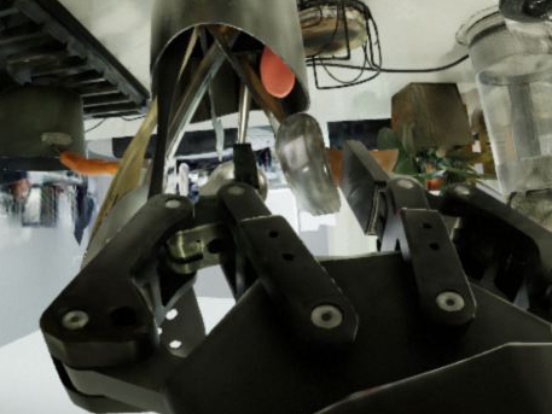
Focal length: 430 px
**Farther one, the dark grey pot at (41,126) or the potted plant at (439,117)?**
the potted plant

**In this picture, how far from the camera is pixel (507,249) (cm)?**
11.0 cm

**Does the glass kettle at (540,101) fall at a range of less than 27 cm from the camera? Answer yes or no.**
no

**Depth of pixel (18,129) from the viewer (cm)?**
51.8 cm

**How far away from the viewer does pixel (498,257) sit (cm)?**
11.4 cm

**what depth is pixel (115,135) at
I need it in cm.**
109.5 cm

